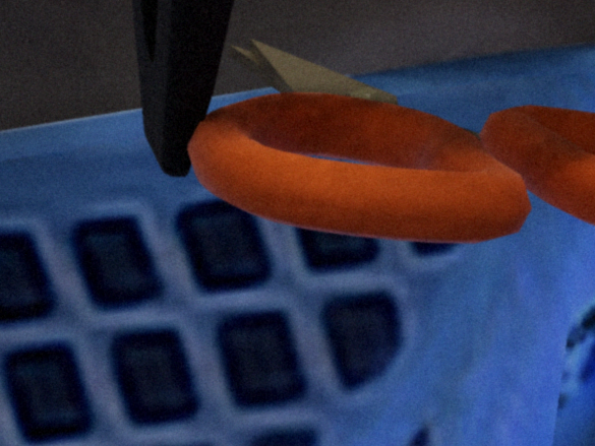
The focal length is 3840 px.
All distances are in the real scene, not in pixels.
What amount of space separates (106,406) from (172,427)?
0.55 inches

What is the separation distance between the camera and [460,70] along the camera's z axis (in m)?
0.790

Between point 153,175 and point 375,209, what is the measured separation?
307mm

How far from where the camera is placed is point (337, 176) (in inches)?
18.89

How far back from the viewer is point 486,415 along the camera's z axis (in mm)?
784

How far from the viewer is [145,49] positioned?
1.731ft

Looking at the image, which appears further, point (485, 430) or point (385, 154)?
point (485, 430)

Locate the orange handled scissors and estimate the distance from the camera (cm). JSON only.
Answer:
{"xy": [576, 176], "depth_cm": 50.9}

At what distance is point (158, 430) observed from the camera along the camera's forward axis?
78.1 centimetres

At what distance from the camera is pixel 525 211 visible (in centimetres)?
48.9

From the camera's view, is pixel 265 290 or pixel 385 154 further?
pixel 265 290

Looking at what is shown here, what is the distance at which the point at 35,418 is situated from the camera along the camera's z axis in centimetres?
77.9

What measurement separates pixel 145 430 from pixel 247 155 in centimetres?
29.8

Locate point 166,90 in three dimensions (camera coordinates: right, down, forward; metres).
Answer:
(-0.018, -0.018, 0.515)

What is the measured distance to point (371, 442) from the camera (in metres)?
0.784

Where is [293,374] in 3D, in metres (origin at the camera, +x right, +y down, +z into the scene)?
(-0.001, 0.031, 0.783)

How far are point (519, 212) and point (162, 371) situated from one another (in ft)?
0.988
